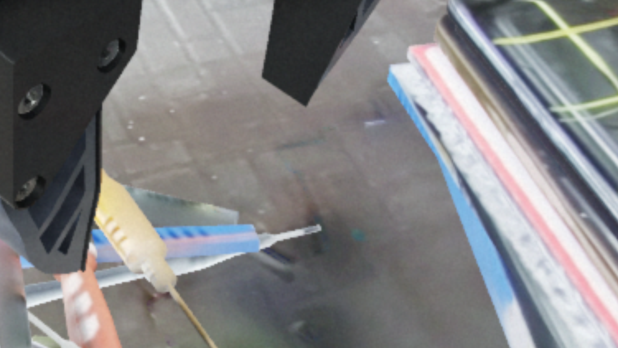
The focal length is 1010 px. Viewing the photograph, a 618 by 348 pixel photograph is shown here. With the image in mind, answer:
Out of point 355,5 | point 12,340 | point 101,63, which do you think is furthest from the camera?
point 12,340

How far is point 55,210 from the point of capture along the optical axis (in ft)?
0.589

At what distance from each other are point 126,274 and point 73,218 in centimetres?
13.9

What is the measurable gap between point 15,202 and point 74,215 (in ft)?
0.111

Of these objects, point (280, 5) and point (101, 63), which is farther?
point (280, 5)

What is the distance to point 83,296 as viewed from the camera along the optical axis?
297mm

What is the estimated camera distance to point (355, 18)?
25.6cm

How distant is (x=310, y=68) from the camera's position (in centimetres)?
26.4

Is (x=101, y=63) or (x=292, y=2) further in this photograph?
(x=292, y=2)

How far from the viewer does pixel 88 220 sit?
19.8 cm

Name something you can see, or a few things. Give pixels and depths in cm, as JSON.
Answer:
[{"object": "gold screwdriver", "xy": [149, 248], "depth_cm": 30.5}, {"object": "thin pen", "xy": [10, 319], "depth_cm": 27.5}]

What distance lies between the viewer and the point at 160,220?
344 mm

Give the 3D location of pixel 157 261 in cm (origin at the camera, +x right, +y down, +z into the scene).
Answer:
(-4.5, 2.6, 30.3)

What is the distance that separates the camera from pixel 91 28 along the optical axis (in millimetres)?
142

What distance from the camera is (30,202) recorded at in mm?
157

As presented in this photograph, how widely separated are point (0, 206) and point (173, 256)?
0.163 metres

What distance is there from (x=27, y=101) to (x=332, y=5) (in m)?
0.123

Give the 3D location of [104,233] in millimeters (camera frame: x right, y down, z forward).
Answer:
(-65, 19, 319)
